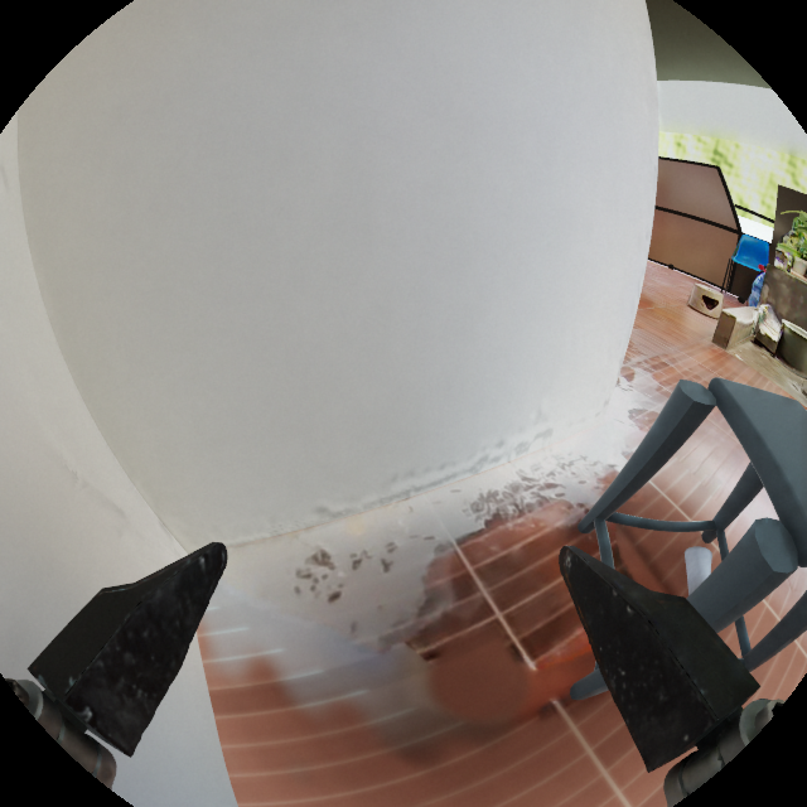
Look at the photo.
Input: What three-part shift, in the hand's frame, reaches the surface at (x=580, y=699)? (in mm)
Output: About 207 mm to the right, 329 mm down and 89 mm forward.
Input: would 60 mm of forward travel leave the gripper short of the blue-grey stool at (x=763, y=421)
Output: yep
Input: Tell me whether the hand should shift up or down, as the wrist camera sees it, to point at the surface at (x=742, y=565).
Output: Down.
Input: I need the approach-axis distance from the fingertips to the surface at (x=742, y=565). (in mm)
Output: About 22 mm along the axis.
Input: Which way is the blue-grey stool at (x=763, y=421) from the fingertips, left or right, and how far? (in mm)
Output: It comes to 343 mm to the right.
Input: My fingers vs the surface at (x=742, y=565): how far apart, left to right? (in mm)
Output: Roughly 226 mm to the right for the surface at (x=742, y=565).
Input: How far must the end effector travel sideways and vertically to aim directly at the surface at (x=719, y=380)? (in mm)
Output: Approximately 343 mm to the right and 27 mm up.
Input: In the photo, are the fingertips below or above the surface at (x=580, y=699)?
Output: The fingertips appear above the surface at (x=580, y=699) in the photo.
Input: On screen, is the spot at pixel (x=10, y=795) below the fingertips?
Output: Yep.
